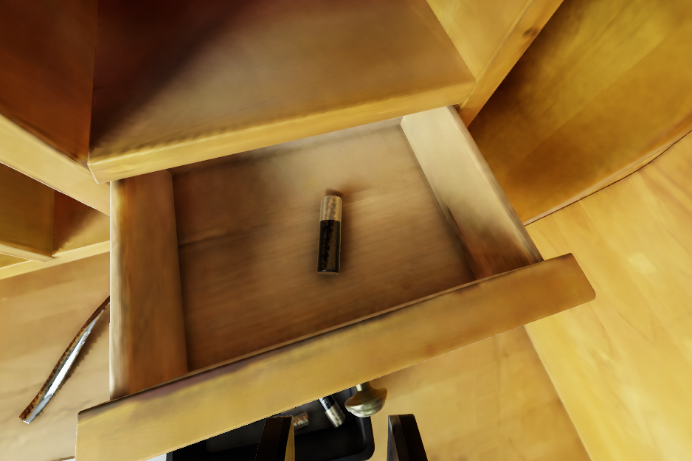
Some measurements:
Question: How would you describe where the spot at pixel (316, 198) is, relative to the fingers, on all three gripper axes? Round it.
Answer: left 1in, up 2in, forward 5in

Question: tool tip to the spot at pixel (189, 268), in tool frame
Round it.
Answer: left 4in, up 0in, forward 4in

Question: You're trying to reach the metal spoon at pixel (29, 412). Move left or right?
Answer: left

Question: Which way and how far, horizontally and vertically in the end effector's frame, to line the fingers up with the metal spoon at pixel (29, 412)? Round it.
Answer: left 12in, down 7in

